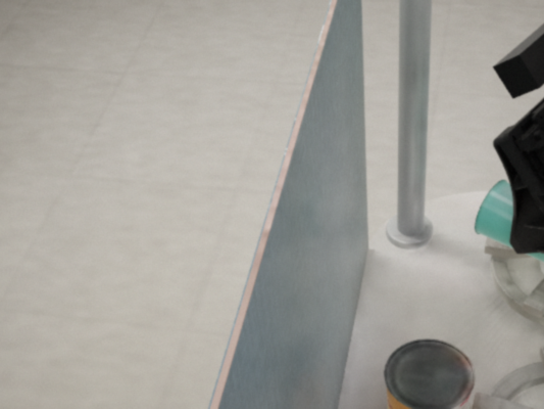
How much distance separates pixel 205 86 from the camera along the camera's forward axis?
1895mm

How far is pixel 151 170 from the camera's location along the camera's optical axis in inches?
67.98

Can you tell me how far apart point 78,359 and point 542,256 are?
33.99 inches

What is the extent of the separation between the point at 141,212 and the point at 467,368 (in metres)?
1.025

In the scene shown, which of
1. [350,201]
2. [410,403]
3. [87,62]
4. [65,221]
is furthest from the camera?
[87,62]

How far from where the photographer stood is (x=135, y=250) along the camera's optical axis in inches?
62.42

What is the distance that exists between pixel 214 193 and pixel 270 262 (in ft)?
3.957

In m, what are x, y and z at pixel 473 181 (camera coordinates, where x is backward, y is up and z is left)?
(-1.634, 0.039, -0.337)

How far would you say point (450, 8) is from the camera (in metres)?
2.020

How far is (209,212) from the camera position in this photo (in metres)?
1.635

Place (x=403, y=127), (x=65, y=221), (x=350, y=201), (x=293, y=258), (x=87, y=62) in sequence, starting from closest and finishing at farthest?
(x=293, y=258), (x=350, y=201), (x=403, y=127), (x=65, y=221), (x=87, y=62)

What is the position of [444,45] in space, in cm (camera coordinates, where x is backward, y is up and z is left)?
(-192.7, 31.4, -34.1)

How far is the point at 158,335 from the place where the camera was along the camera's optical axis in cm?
145.0

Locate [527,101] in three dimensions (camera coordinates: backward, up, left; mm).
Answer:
(-1776, 187, -466)

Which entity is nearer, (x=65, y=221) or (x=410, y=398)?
(x=410, y=398)

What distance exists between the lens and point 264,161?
1.718 meters

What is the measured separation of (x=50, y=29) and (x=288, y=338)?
5.569ft

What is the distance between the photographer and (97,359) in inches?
56.23

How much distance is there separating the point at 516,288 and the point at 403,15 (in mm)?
250

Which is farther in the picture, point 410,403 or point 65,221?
point 65,221

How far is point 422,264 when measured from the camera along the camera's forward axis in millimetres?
846

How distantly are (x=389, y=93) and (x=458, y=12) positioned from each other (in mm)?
306

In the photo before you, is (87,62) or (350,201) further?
(87,62)
